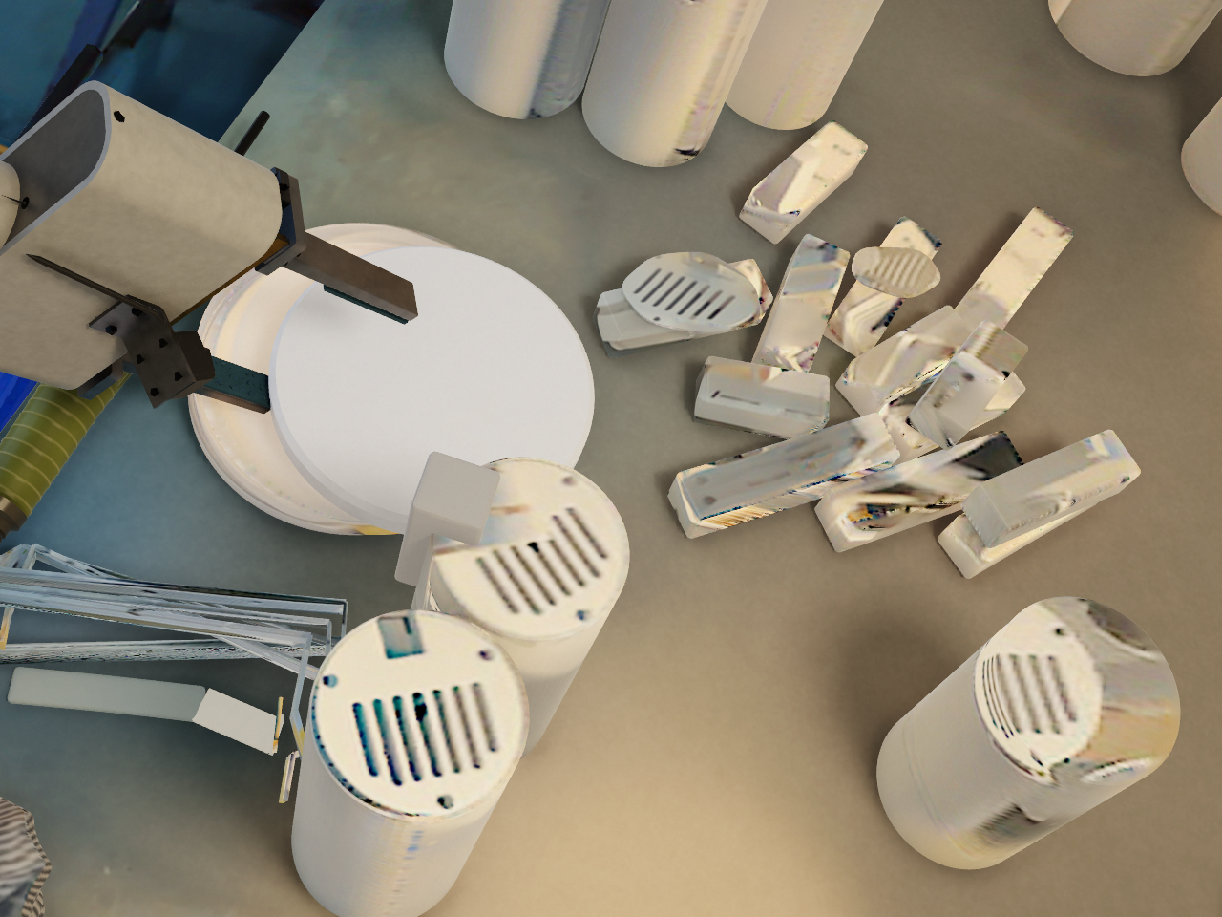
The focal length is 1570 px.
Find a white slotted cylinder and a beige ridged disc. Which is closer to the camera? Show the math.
White slotted cylinder: at (389, 806), depth ≈ 56.8 cm
Beige ridged disc: at (873, 269), depth ≈ 92.8 cm
Depths: 56.8 < 92.8
Closer to the camera: white slotted cylinder
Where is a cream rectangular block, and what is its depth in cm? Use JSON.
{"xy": [803, 317], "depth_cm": 90.6}
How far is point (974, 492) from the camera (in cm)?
85.0
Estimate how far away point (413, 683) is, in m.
0.592
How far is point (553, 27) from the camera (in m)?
0.900
